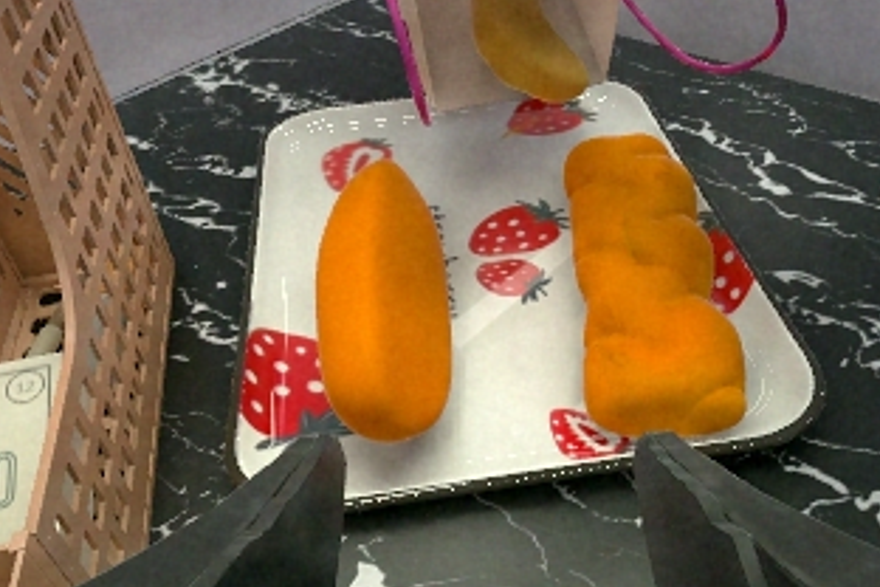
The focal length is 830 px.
What is the separation between the fingertips and the braided long bread at (655, 325)?
About 23.5 cm straight-line.

How far ahead along the tool axis is the smooth long bread loaf at (393, 376) from the TCP?
The smooth long bread loaf at (393, 376) is 11.7 cm ahead.

What distance separates the curved tan food at (517, 49) from the camera?
Maybe 47.0 cm.

Measure how far point (748, 444) is from the gripper's fingertips.
23.1 cm away.

